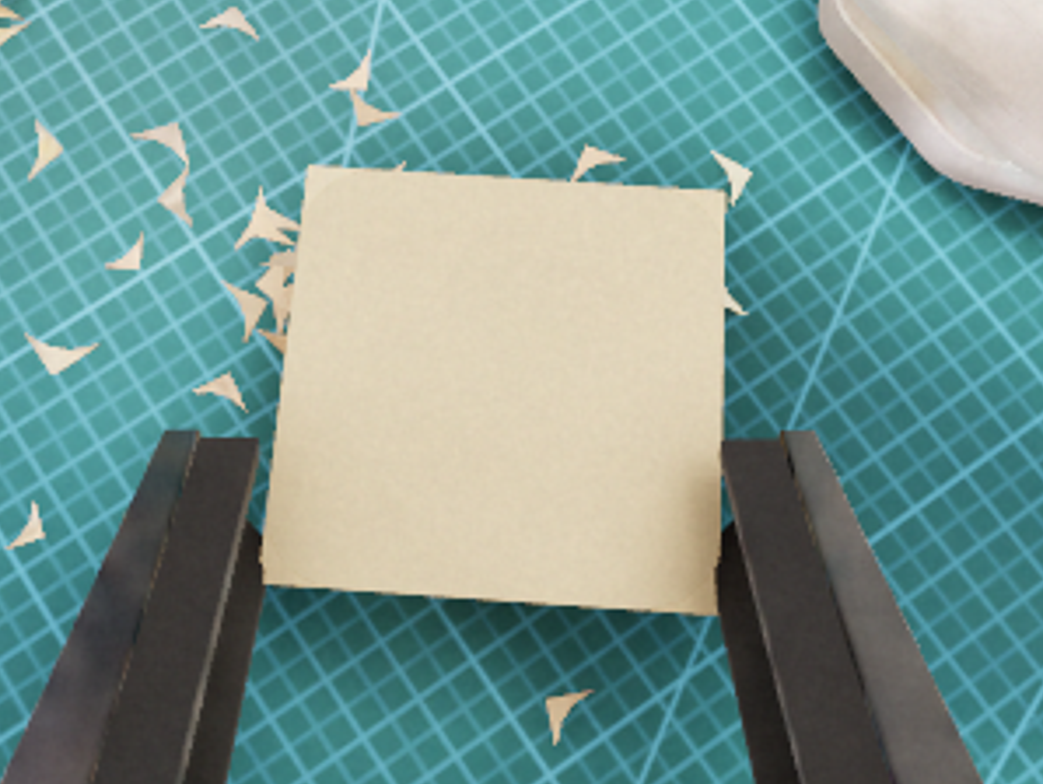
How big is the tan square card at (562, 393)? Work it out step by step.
Actual span ≈ 5.9 cm
Opposite edges: (283, 376), (720, 403)
Span in the image = √((720 - 283)² + (403 - 376)²) = 438 px
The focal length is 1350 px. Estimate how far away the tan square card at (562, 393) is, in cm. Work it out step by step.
Distance from the camera = focal length · actual span / span in the image = 1350 · 5.9 / 438 = 18.2 cm
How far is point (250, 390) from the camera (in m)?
0.22
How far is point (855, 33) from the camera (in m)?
0.22
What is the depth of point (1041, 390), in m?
0.22
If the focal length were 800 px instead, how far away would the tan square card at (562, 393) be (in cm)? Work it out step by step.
Distance from the camera = focal length · actual span / span in the image = 800 · 5.9 / 438 = 10.8 cm
